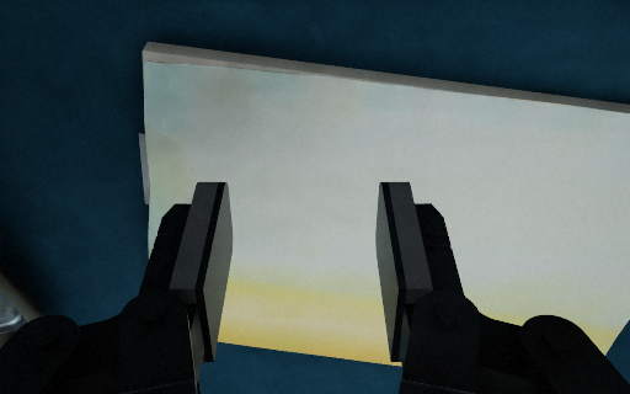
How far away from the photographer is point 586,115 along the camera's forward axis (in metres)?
0.235

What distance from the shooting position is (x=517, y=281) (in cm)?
28.3

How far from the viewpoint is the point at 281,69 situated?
0.231 metres

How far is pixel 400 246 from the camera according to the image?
0.452ft

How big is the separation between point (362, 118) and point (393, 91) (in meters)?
0.015

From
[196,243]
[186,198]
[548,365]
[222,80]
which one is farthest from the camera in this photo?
[186,198]

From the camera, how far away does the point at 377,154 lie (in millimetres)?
248

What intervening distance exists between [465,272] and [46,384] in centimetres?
20.2

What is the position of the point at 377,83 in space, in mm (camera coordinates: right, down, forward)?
(21, -39, 231)

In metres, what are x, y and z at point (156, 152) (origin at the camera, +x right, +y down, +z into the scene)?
(-0.059, -0.017, 0.252)

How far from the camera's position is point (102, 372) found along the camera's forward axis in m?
0.118

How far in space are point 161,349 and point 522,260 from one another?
0.640 feet

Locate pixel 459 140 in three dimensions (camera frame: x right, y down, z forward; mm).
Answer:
(52, -20, 243)

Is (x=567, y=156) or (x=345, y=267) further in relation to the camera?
(x=345, y=267)

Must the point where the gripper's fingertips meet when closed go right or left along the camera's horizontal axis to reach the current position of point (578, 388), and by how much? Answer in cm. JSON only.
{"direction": "right", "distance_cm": 4.6}

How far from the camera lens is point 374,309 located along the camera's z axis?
0.982 ft

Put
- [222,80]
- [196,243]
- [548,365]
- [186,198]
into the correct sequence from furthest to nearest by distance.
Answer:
[186,198] > [222,80] > [196,243] > [548,365]

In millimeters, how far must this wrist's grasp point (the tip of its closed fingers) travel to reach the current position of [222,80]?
92

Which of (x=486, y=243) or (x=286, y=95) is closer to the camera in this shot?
(x=286, y=95)

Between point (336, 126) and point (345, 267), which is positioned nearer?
point (336, 126)

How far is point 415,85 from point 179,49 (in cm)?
8.3

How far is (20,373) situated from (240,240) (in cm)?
16.6

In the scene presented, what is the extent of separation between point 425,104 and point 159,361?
0.150 metres

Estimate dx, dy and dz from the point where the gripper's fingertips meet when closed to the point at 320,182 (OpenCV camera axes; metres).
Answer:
(0.005, -0.012, 0.097)

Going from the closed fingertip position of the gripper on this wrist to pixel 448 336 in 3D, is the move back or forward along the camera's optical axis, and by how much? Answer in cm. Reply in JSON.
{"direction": "back", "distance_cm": 4.2}

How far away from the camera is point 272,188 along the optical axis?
0.852 feet

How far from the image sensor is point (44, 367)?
4.44 inches
